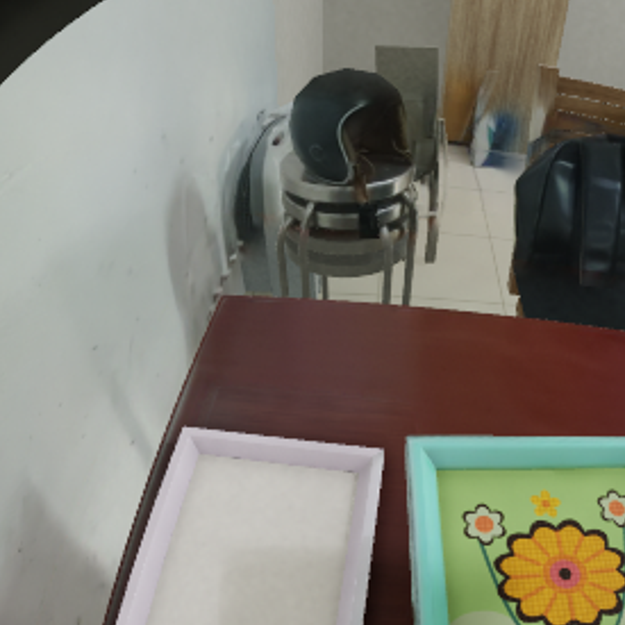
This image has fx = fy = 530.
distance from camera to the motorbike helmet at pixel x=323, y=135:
98.9 cm
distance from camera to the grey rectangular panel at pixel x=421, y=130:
141.9 cm
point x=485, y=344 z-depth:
41.5 cm
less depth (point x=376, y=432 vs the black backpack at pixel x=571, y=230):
Point x=376, y=432
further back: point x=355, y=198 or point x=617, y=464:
Point x=355, y=198
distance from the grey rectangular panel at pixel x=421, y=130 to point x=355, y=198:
55.2 cm
